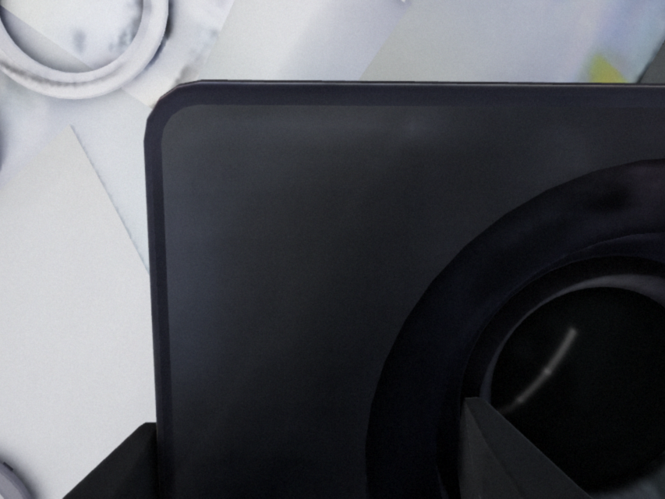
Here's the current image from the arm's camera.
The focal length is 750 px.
Please tell me the depth of the point at (468, 291) as seen from the camera. Reply in plain English.
The point at (468, 291) appears at a camera distance of 10.5 cm.
What's the depth to the point at (475, 278)? Reply in plain English.
The photo places the point at (475, 278) at a depth of 10.5 cm.
What's the distance to the point at (31, 383) from the camera position? Reply in plain English.
Looking through the camera, the point at (31, 383) is about 37.4 cm away.
Which would the camera see as farther away: the point at (455, 440) or the point at (355, 175)? Reply in plain English.
In this photo, of the point at (455, 440) and the point at (355, 175), the more distant one is the point at (455, 440).
Depth of the point at (307, 251) from the viewer? Reply in plain English.
The point at (307, 251) sits 9.9 cm from the camera.
Give me the depth of the point at (336, 401). Reply in plain English.
The scene depth at the point at (336, 401) is 10.3 cm.
What's the distance between the point at (468, 291) and the point at (307, 251)? Reply in plain English.
The 3D distance between the point at (468, 291) and the point at (307, 251) comes to 2.4 cm.
